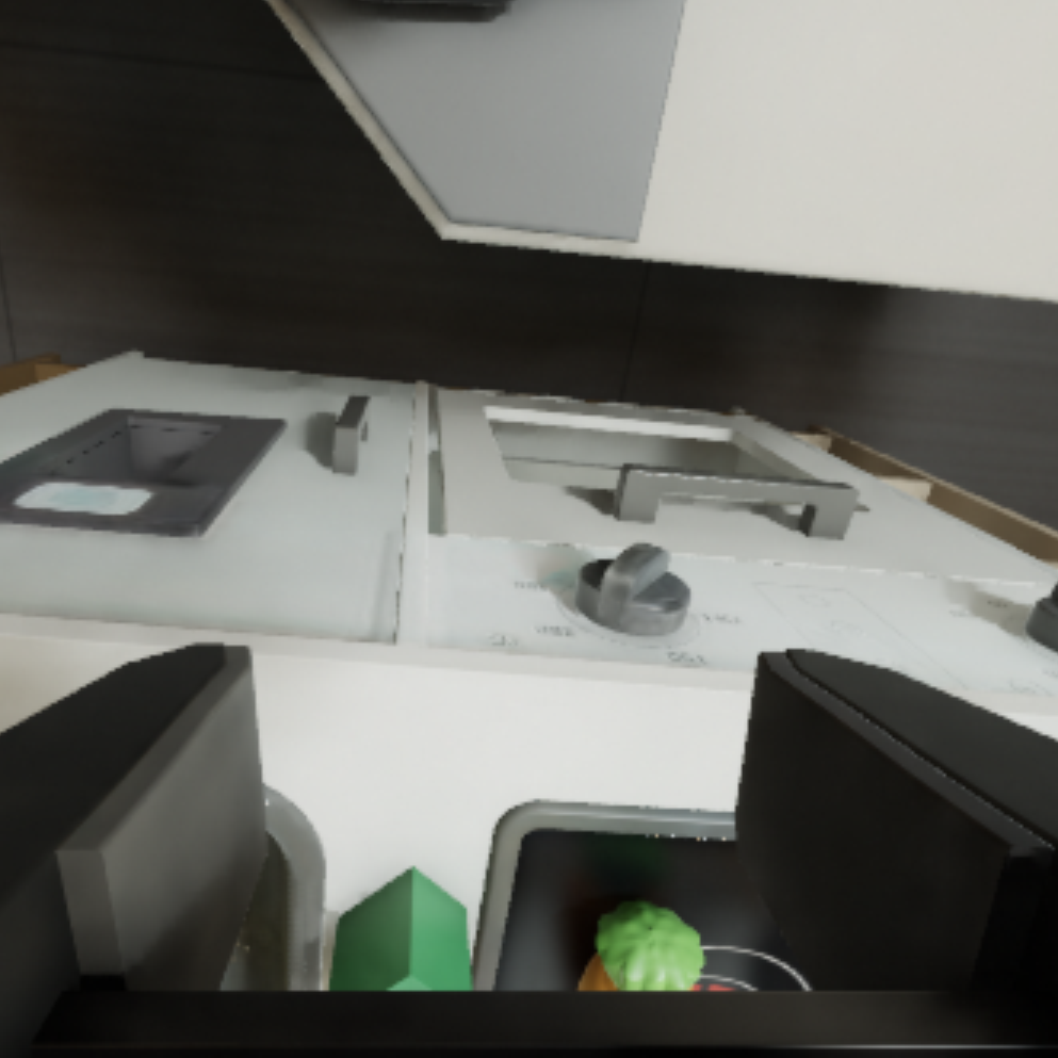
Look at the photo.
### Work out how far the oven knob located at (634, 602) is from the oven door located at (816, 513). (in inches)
approximately 6.9 inches

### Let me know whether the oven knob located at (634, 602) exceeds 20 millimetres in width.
yes

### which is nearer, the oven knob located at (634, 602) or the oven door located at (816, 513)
the oven knob

